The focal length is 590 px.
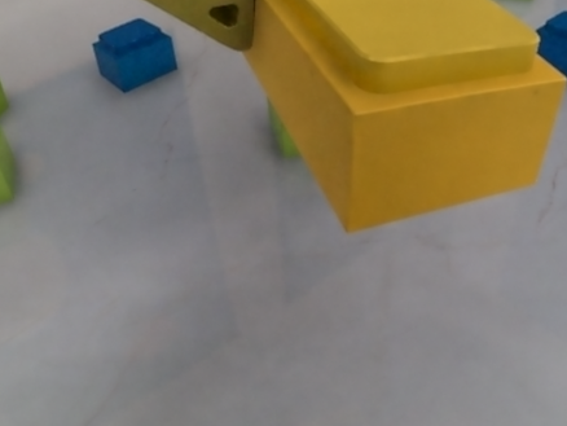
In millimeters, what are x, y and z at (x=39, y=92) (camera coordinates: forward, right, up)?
(297, -133, 66)

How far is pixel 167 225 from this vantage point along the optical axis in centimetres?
20.7

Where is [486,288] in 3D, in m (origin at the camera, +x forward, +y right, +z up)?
(0.174, 0.063, -0.023)

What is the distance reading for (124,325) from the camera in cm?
17.5

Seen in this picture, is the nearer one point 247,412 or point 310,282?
point 247,412

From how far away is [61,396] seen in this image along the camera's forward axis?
0.516ft

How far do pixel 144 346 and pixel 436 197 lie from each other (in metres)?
0.118

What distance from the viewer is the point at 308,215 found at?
0.205 m

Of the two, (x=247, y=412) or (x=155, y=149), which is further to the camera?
(x=155, y=149)

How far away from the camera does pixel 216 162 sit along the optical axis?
0.233m

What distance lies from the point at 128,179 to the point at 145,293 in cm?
6.3

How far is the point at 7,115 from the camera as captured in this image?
0.282 metres

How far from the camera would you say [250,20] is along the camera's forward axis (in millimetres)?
98

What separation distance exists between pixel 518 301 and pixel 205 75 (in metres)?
0.190

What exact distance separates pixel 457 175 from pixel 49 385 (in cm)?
13.7

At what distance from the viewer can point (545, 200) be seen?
0.201m
